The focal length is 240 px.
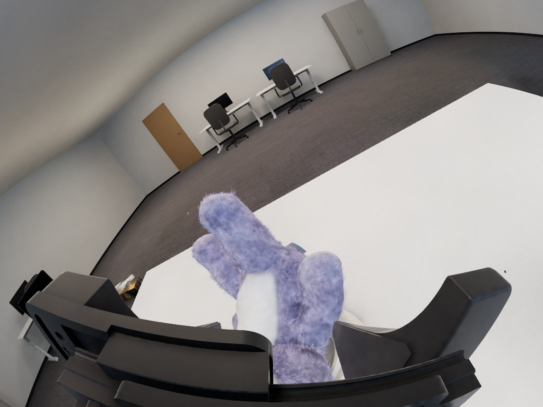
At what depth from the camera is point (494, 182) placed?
29.5cm

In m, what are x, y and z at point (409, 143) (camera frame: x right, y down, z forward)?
(0.346, -0.150, 0.528)

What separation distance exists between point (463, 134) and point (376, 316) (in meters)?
0.466

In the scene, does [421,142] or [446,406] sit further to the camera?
[421,142]

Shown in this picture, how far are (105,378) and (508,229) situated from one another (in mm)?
423

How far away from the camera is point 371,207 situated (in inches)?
17.51

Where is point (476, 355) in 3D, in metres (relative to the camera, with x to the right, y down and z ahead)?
(0.223, 0.166, 0.156)

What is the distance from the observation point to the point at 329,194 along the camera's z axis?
55.9 centimetres

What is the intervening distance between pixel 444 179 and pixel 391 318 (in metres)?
0.285

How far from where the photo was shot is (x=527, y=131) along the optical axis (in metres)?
0.295

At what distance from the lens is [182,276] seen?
63.2 cm

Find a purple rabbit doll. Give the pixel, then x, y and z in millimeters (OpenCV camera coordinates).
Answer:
(292, 307), at (20, 100, 219)

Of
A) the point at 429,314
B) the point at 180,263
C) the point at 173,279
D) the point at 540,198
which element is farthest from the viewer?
the point at 180,263

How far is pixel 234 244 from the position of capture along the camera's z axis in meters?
0.250

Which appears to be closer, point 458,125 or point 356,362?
point 356,362

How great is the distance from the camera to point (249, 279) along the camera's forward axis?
251mm

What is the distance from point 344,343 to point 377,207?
364mm

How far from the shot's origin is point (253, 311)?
224 mm
